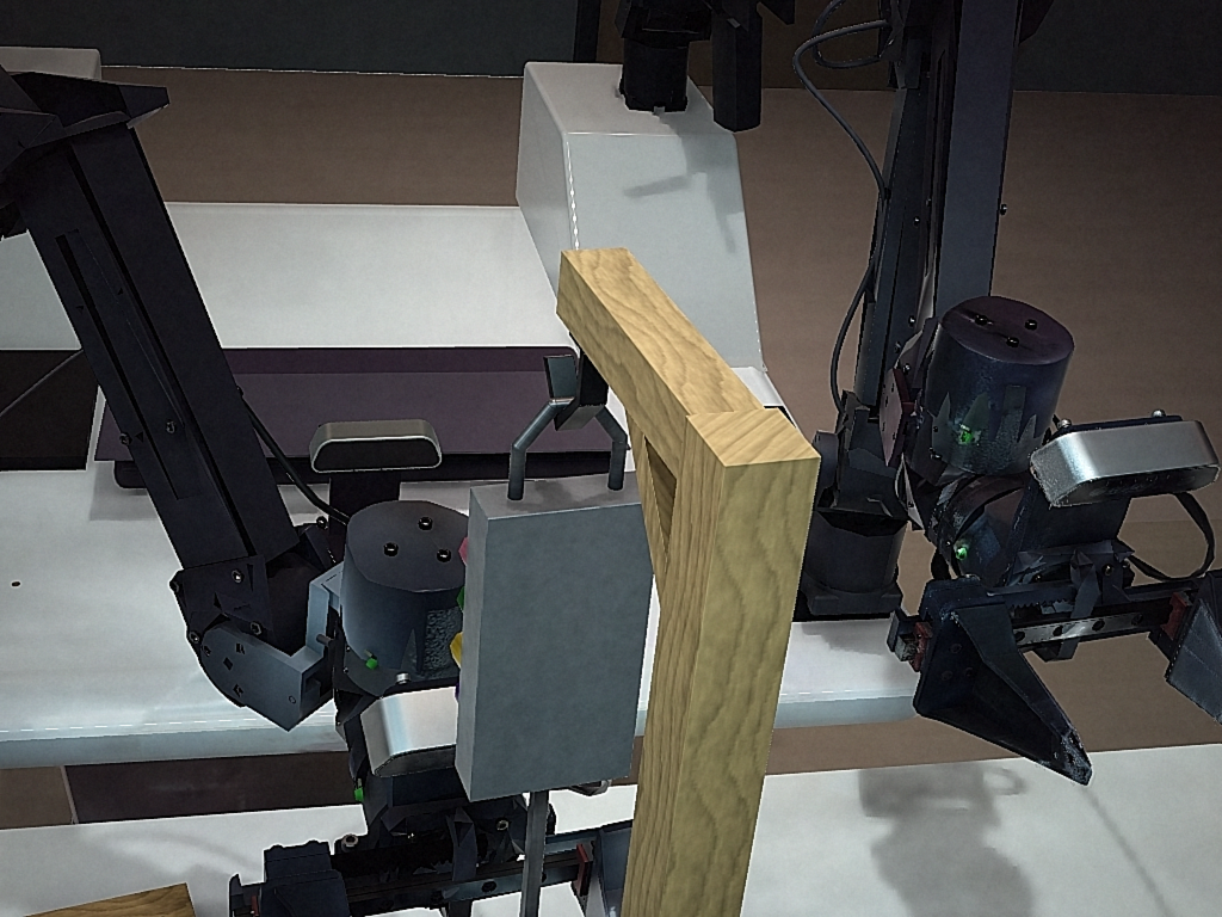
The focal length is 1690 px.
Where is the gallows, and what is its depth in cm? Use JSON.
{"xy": [707, 681], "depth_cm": 37.2}
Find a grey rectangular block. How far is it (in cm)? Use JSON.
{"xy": [560, 689], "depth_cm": 50.4}
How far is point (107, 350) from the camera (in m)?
0.718
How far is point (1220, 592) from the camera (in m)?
0.722
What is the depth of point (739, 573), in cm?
35.9
